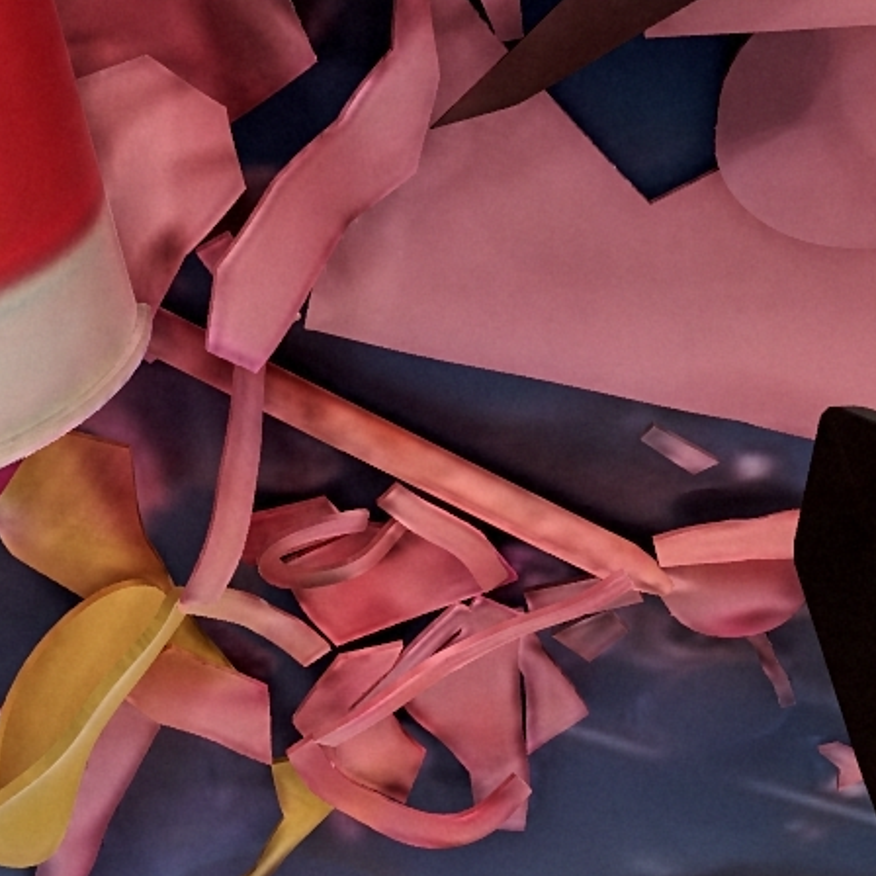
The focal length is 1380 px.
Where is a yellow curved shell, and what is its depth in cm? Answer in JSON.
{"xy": [114, 644], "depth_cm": 26.3}
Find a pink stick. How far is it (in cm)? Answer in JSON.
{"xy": [401, 450], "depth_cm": 23.6}
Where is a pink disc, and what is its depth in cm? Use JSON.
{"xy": [792, 114], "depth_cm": 20.1}
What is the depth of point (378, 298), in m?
0.227
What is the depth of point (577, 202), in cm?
21.4
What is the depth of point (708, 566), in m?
0.239
